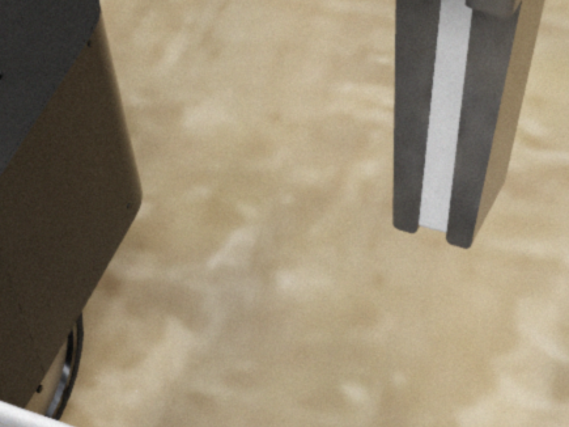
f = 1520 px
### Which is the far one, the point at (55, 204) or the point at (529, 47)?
The point at (55, 204).

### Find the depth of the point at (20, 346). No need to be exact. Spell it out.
One hundred forty-nine centimetres.

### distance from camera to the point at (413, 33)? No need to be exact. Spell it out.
Twenty-three centimetres.

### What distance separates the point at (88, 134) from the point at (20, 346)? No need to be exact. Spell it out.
Twenty-two centimetres.

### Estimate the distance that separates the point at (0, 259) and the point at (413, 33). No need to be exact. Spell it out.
One hundred twenty centimetres.

